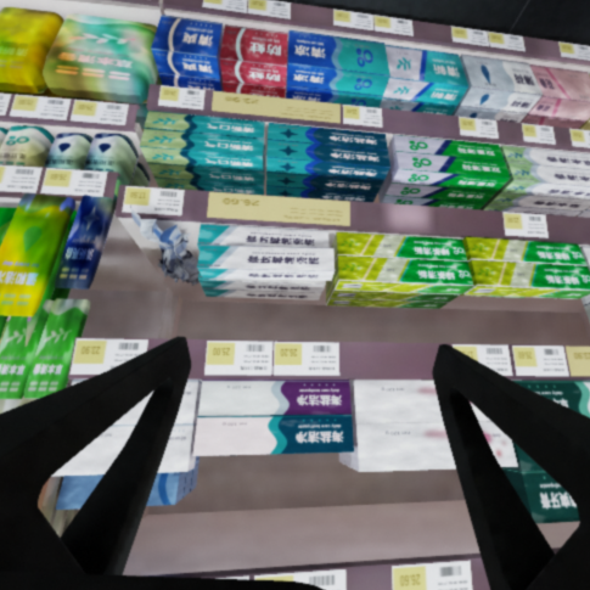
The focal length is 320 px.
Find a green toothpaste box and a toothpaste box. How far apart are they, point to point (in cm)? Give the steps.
Green toothpaste box: at (506, 273), depth ≈ 53.1 cm
Toothpaste box: at (286, 392), depth ≈ 41.4 cm
Gap in the image plane ≈ 39.1 cm
Depth gap = 53.1 - 41.4 = 11.7 cm
Distance = sqrt(gap in the image plane^2 + depth gap^2) = sqrt(39.1^2 + 11.7^2) = 40.8 cm
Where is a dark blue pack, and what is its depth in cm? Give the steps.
Position in the image: (100, 218)
Edges: (71, 228), (105, 240)
Span in the image = sqrt((105 - 71)^2 + (240 - 228)^2) = 36 px
Physical span ≈ 5.0 cm
Depth = focal length * physical span / span in the image = 320 * 5.0 / 36 = 44.4 cm
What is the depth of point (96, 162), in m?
0.525
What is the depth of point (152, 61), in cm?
63.5
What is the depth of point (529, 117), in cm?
75.6
